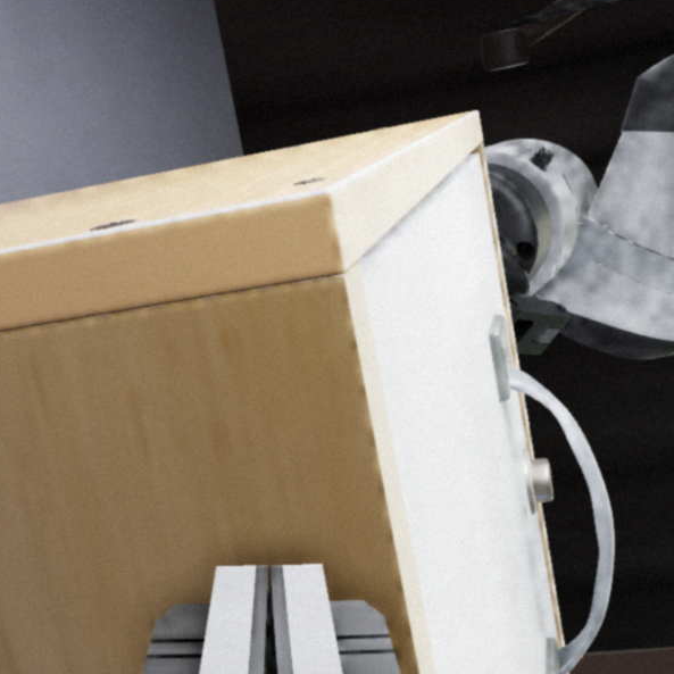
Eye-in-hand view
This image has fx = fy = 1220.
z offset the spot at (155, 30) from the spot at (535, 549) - 12.7 inches.
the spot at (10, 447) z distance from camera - 7.0 inches.
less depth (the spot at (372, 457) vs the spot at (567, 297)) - The spot at (372, 457).
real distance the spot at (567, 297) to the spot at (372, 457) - 22.9 inches.
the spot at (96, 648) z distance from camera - 7.2 inches.
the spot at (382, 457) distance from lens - 6.7 inches.
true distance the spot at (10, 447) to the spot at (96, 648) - 1.3 inches.
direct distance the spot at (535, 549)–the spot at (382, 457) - 10.7 inches.
